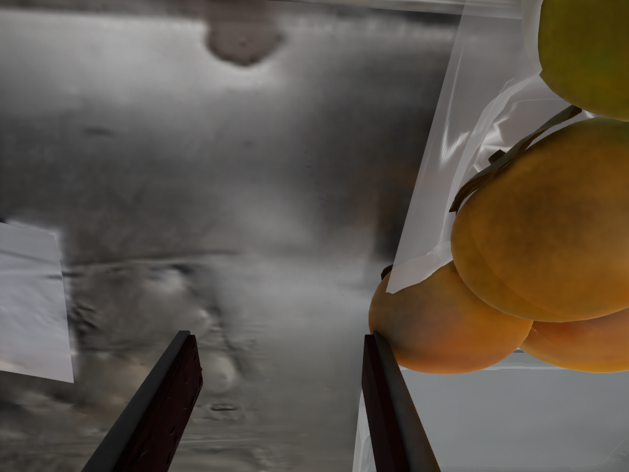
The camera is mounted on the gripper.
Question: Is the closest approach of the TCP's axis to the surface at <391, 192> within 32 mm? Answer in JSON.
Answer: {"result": false}

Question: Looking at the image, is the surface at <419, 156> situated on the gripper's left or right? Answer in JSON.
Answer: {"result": "right"}

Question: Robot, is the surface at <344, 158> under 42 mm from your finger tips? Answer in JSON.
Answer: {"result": false}

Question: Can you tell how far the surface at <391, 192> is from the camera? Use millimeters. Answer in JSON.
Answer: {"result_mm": 116}

